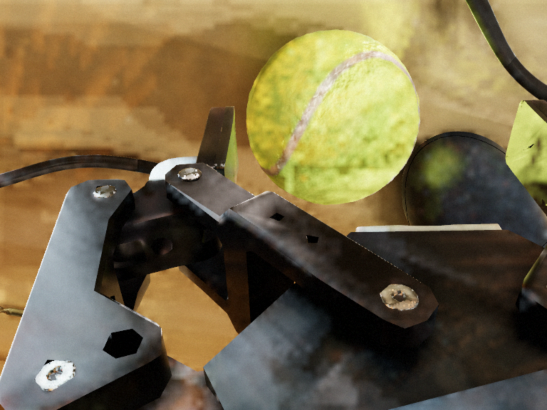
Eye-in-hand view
The spot at pixel (16, 41) vs. the power cord @ (481, 17) — which is nearer the gripper? Tell me briefly.
Answer:
It would be the power cord @ (481, 17).
Relative to my gripper, is the spot at pixel (149, 164) on the left or the right? Tell me briefly.
Answer:
It's left for the spot at pixel (149, 164).
What is the forward (approach-axis) distance from the jaw tips to the spot at pixel (149, 164)? Tell me briefly.
Answer:
Roughly 4.8 centimeters.
